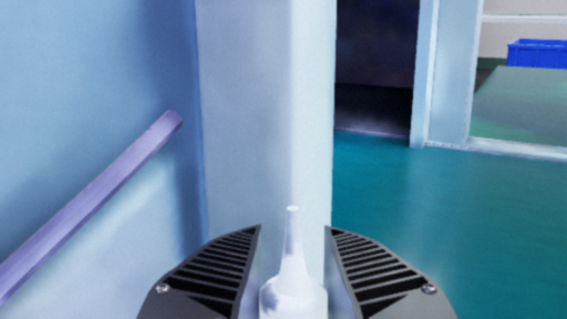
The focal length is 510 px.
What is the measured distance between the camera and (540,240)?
36.9 cm

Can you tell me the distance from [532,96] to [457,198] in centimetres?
53.4

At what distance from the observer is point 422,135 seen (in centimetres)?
58.3

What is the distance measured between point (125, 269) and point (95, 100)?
5.9cm

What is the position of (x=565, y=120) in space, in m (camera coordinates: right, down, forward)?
(0.395, -0.055, 0.721)

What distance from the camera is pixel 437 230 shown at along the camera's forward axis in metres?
0.386

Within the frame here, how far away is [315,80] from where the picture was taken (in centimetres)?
19.0

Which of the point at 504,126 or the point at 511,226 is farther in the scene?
the point at 504,126

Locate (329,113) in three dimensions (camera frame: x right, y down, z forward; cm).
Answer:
(1.9, -1.9, 20.7)

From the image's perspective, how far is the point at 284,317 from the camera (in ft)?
0.493

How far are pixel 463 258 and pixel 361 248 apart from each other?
0.224 m

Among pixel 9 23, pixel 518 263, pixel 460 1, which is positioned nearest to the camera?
pixel 9 23

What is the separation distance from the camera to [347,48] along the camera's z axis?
100.8 cm

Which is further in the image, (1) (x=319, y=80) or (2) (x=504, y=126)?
(2) (x=504, y=126)

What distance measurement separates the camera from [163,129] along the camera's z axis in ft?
0.561

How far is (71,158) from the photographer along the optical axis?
0.482ft

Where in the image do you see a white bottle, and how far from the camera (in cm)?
(274,302), 15.2 cm

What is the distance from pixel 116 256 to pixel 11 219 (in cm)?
4.3
